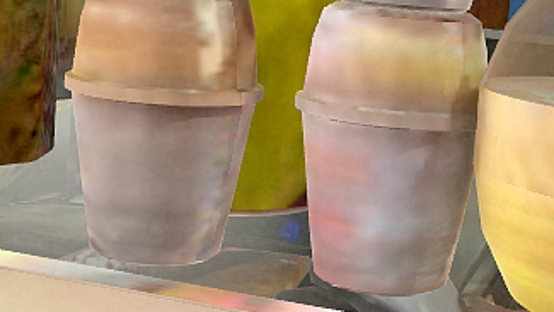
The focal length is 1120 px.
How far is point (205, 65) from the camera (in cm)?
42.7
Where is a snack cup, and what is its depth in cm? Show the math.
Pixel: (406, 86)
Opposite edges: (364, 294), (399, 10)
Size in pixels = sqrt((399 - 364)^2 + (294 - 10)^2) = 286 px
True size: about 11.0 cm
Distance = focal length * true size / size in pixels = 1120 * 11.0 / 286 = 43.1 cm
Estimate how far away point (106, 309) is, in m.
0.41
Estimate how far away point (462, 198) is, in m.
0.43
